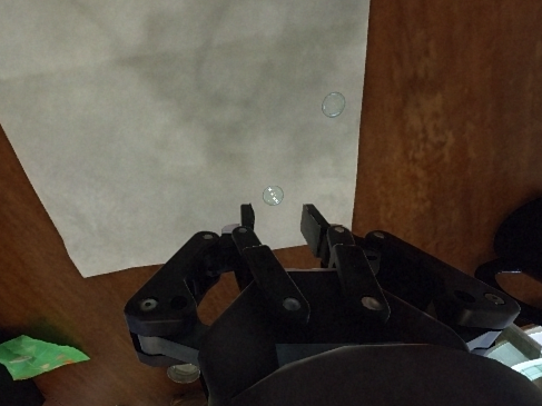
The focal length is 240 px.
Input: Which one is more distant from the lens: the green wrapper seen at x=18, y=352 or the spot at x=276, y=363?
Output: the green wrapper seen at x=18, y=352
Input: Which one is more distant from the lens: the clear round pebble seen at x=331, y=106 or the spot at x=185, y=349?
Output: the clear round pebble seen at x=331, y=106
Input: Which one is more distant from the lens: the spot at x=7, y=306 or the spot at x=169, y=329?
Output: the spot at x=7, y=306
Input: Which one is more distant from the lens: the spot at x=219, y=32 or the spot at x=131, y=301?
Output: the spot at x=219, y=32
